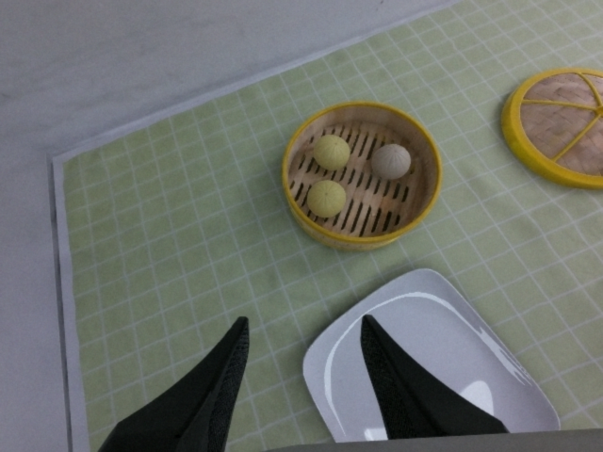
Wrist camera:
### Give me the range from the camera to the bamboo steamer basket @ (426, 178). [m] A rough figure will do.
Depth: 0.33 m.

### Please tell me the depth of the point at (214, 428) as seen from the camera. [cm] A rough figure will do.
8 cm, roughly.

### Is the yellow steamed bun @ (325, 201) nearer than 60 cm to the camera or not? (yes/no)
Yes.

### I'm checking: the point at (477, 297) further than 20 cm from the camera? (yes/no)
Yes.

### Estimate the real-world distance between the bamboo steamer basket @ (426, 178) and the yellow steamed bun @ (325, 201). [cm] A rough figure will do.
Roughly 16 cm.

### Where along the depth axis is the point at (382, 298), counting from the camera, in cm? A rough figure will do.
Roughly 30 cm.

